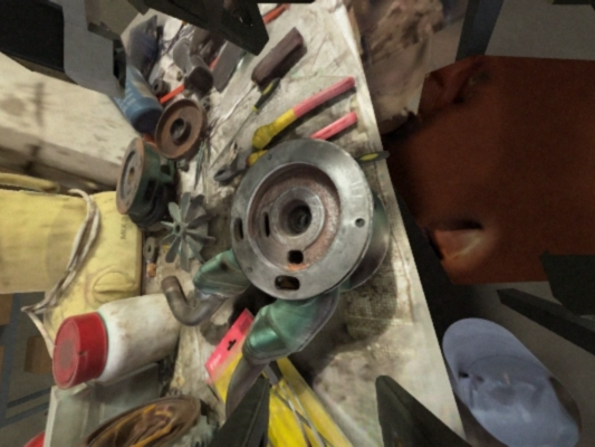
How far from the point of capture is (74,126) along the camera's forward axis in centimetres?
35.0

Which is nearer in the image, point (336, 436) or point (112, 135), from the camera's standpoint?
point (336, 436)

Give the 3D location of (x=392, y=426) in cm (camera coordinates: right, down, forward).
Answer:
(3.0, 6.4, 6.8)

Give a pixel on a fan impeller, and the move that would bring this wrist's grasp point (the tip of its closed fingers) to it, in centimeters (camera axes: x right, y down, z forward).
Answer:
(194, 228), offset (-15.6, -5.8, 22.0)

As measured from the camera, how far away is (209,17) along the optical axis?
0.013 meters

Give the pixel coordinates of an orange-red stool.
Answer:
(477, 191)

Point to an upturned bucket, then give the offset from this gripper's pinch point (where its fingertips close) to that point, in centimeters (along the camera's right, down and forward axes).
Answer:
[511, 397], offset (45.9, 31.4, 38.3)

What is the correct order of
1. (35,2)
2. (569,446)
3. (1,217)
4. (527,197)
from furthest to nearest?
1. (569,446)
2. (527,197)
3. (1,217)
4. (35,2)

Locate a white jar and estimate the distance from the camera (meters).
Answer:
(137, 335), 0.261 meters

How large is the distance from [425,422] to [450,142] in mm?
518

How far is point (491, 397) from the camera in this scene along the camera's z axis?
480 mm

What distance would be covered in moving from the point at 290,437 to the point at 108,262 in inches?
13.64

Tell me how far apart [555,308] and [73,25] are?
0.777 m

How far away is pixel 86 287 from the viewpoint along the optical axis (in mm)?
312

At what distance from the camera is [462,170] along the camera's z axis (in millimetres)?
420

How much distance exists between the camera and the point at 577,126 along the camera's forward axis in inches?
13.80

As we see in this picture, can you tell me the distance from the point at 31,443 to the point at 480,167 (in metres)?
0.856

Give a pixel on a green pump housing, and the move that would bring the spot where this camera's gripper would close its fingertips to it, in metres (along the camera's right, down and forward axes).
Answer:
(308, 255), offset (-0.002, -0.041, 0.073)

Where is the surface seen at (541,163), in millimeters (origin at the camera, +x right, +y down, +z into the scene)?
(423, -104, 367)

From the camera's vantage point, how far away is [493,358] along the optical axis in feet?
1.600

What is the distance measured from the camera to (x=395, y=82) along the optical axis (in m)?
0.691

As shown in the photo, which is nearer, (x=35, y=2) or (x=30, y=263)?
(x=35, y=2)
